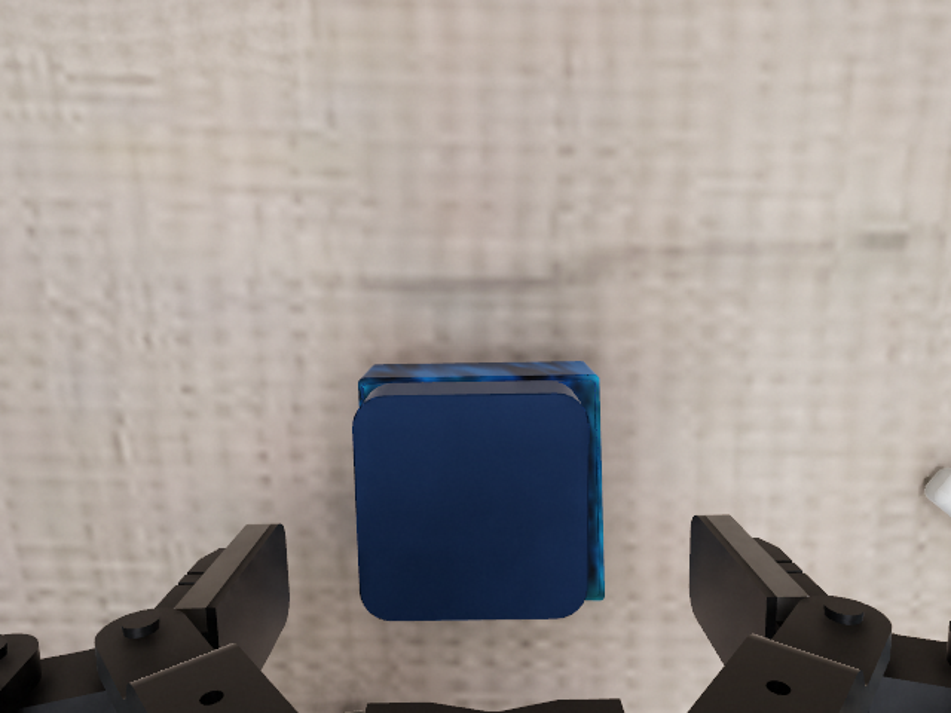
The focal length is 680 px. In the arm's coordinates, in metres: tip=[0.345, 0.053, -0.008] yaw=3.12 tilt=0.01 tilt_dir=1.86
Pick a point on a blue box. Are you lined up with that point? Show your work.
Blue box: at (483, 517)
Spot straight below the gripper: (486, 513)
Gap right in the image ≈ 0.000 m
Gap up in the image ≈ -0.001 m
Image right, in the arm's axes = (cos(yaw), sin(yaw)) = (cos(3.12), sin(3.12)) = (-1.000, 0.022)
Image up, in the arm's axes = (-sin(yaw), cos(yaw)) = (-0.022, -1.000)
Move = gap right × image right + gap up × image up = 0.000 × (-1.000, 0.022) + (-0.001) × (-0.022, -1.000) = (0.000, 0.001) m
Goal = tip + move = (0.345, 0.053) + (0.000, 0.001) = (0.345, 0.054) m
Length of the move = √(0.000² + 0.001²) = 0.001 m
Lined up (within 0.02 m)? 0.001 < 0.02, so yes
